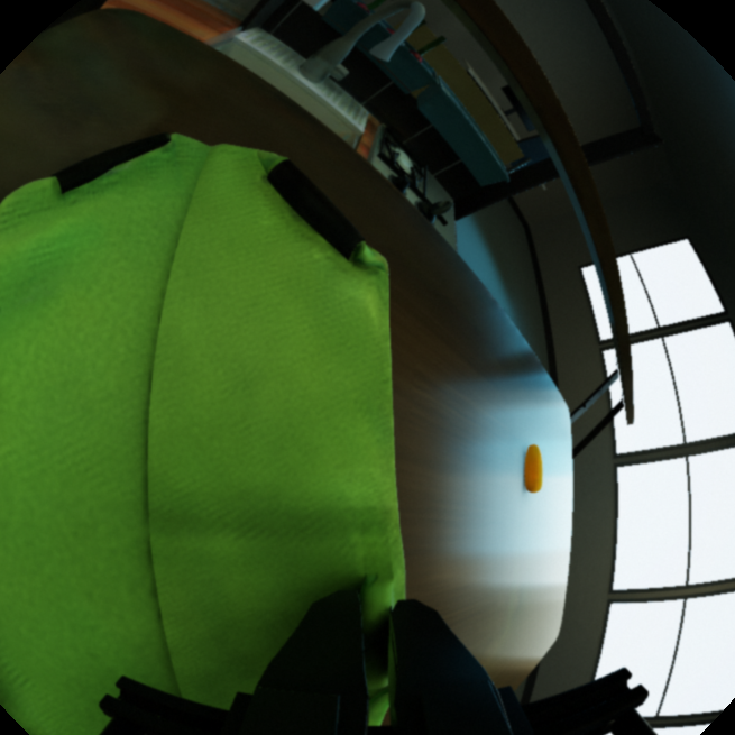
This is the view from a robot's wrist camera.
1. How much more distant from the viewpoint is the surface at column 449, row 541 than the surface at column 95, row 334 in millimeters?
~103 mm
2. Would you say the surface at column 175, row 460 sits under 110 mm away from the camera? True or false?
true
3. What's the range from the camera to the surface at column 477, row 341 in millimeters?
~258 mm
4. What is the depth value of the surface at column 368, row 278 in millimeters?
~113 mm
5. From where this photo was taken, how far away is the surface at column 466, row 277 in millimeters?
~273 mm
